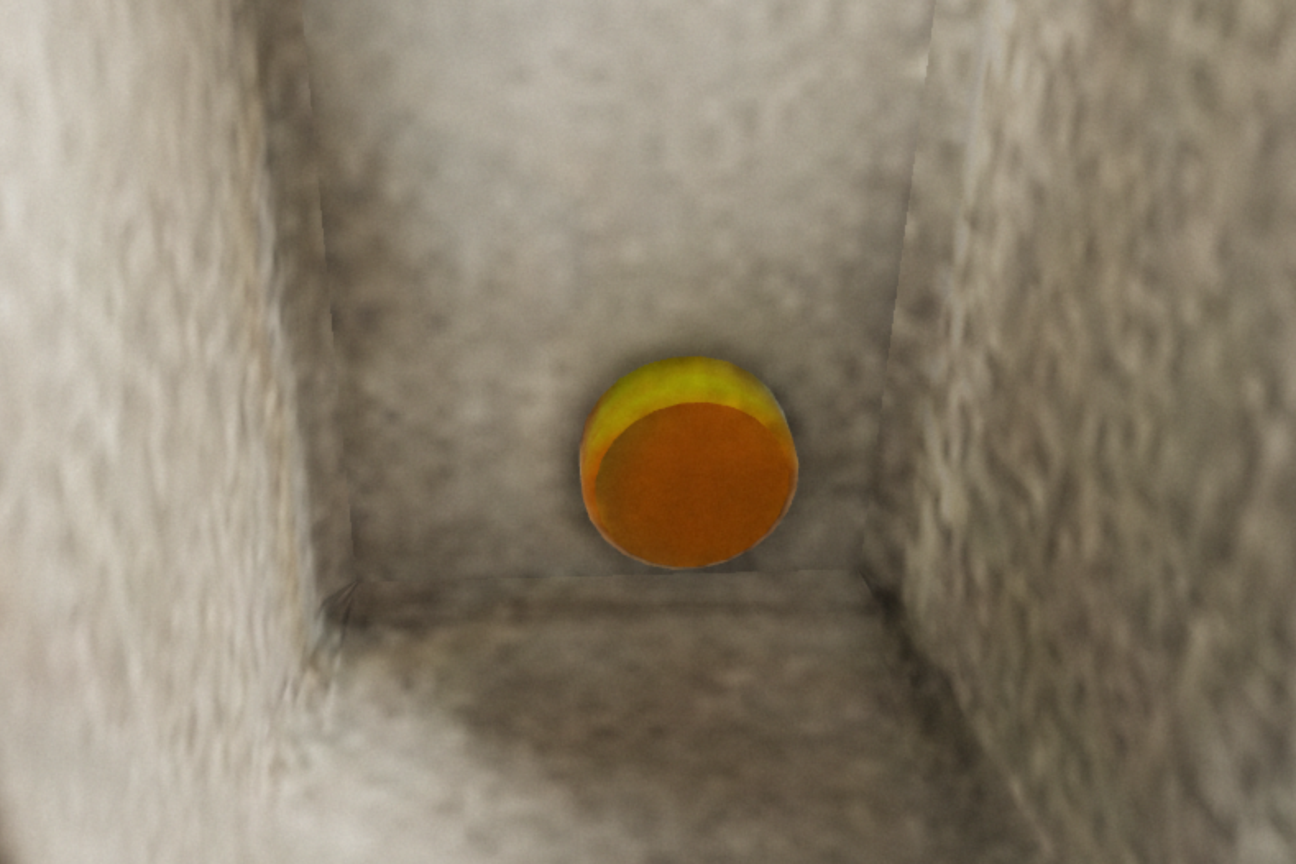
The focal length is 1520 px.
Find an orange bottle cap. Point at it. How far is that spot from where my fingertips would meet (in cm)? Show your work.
Where the fingertips would meet: pixel (662, 628), depth ≈ 9.7 cm
Orange bottle cap: pixel (728, 462), depth ≈ 12.4 cm
Ahead = object depth − fingertip depth = 12.4 − 9.7 = 2.7 cm
Right of the fingertips ≈ 0.8 cm
Down from the fingertips ≈ -1.2 cm
Straight-line distance = √(ahead² + right² + down²) = √(2.7² + 0.8² + (-1.2)²) = 3.1 cm
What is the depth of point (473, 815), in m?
0.12
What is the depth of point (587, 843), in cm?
11.9
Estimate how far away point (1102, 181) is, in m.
0.10
